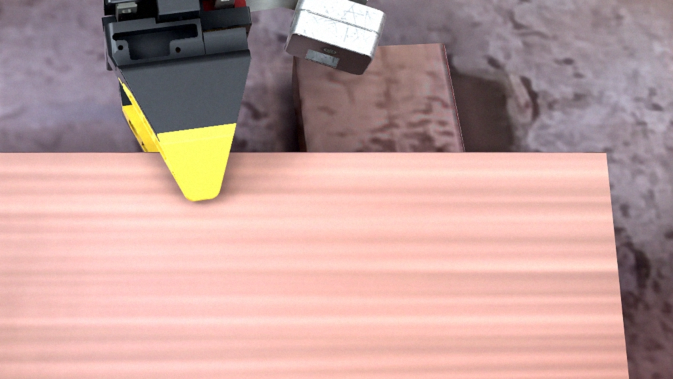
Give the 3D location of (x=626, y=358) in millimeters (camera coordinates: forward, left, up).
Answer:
(734, -132, -77)

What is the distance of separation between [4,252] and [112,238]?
0.049 metres

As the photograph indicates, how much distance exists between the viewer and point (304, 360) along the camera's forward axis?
72.0 cm

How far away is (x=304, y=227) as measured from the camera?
2.437 feet

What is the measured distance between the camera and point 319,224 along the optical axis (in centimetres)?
74.4

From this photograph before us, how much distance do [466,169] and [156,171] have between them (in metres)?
0.145

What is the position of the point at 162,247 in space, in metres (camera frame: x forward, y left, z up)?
(0.734, 0.080, -0.026)

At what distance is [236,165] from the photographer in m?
0.751

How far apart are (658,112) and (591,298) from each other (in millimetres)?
189

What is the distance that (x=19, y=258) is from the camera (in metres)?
0.726

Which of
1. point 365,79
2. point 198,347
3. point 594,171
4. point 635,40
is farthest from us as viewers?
point 635,40

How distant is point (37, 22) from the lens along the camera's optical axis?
90.1 cm

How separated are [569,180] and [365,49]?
11.5 centimetres

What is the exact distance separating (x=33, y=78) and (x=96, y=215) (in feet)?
0.553

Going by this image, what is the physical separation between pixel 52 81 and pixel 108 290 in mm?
193

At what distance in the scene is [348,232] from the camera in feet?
2.441

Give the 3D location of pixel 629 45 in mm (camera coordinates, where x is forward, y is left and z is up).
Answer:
(921, -168, 83)

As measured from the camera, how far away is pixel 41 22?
90.1 centimetres

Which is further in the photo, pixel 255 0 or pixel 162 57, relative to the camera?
pixel 255 0

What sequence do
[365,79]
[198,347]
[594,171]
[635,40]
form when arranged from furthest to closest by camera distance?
1. [635,40]
2. [365,79]
3. [594,171]
4. [198,347]

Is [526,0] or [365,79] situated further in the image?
[526,0]

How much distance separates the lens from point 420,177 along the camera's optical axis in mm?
757

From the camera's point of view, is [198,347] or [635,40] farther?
[635,40]
